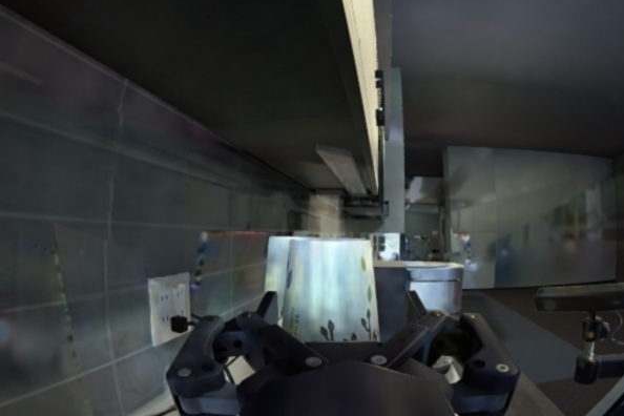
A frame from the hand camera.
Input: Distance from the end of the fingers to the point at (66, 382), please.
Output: 37.8 cm
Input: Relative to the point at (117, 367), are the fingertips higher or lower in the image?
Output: higher
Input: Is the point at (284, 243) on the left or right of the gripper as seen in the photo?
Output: left
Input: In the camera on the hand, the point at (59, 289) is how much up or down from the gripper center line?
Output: down: 3.9 cm
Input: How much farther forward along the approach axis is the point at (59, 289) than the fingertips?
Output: 4.3 cm
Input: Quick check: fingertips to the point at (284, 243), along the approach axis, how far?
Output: 7.3 cm
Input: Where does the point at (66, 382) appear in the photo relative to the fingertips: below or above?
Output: below
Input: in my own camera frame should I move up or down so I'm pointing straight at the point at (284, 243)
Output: up
